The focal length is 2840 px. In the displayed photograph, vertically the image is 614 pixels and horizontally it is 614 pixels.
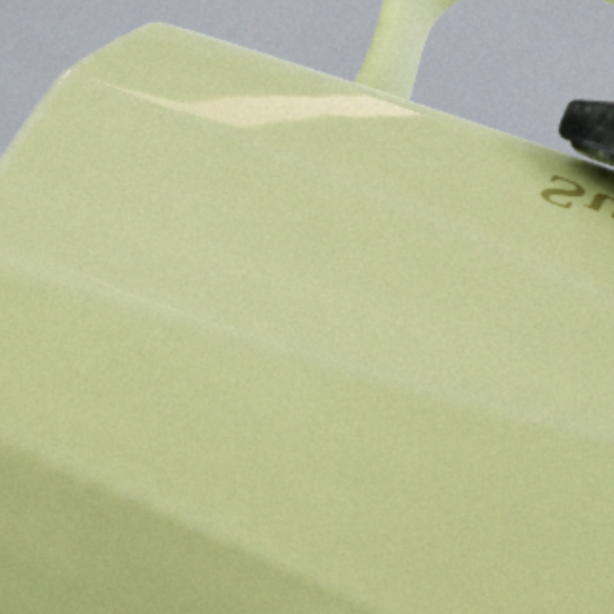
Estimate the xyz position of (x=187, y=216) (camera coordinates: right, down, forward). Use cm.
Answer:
(-1.3, -1.0, 31.2)

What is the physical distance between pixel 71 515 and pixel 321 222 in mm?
42

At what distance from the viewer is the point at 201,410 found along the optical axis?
0.998 feet

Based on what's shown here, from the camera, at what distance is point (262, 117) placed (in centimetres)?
32.1

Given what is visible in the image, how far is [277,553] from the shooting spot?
0.987ft

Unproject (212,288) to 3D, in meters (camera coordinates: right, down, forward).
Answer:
(-0.010, -0.002, 0.307)

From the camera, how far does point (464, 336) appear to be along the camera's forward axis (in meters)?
0.298

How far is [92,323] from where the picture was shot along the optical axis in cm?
31.0

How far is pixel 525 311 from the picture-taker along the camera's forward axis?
0.299 m

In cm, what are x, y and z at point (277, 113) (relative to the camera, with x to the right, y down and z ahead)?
(-0.3, -2.2, 32.3)

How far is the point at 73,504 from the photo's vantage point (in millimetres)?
312

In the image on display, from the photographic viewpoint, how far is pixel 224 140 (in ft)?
1.042

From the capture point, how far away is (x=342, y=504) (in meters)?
0.298
